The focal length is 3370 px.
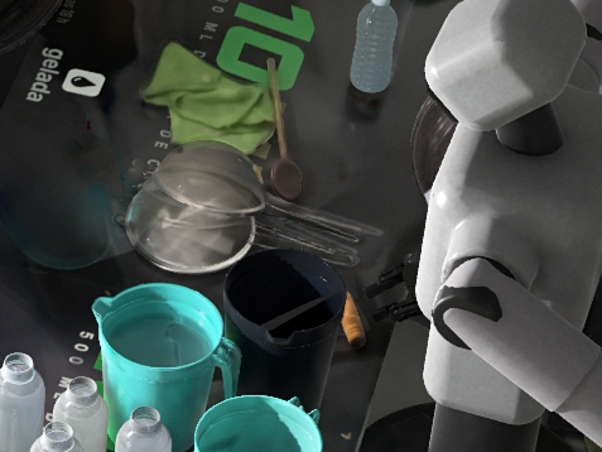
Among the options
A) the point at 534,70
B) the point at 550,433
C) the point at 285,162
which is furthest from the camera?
the point at 550,433

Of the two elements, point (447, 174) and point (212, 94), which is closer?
point (447, 174)

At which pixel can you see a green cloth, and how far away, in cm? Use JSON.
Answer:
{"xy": [227, 120], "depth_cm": 470.4}

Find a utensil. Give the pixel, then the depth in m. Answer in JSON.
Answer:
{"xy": [354, 335], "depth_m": 4.409}

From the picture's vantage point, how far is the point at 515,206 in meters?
3.744

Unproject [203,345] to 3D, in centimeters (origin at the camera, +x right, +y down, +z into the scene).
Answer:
(-12.2, 15.0, 422.6)

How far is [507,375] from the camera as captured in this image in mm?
3697

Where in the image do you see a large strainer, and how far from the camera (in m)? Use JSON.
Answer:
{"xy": [163, 221], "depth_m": 4.501}

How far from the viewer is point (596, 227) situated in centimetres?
375.1

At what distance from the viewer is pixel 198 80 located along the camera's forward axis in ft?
15.652

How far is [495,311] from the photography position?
144.09 inches

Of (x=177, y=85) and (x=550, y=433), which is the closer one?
(x=177, y=85)

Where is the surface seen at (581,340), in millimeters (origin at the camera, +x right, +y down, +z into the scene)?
(307, 125, 3687)

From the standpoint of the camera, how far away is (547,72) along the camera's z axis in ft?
11.999

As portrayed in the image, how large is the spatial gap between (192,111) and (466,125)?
102.9cm

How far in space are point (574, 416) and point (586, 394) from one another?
0.031 metres

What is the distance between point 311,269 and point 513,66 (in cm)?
70.2

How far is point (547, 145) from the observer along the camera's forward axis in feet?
12.440

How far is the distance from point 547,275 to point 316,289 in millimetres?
575

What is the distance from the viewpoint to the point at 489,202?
374.7cm
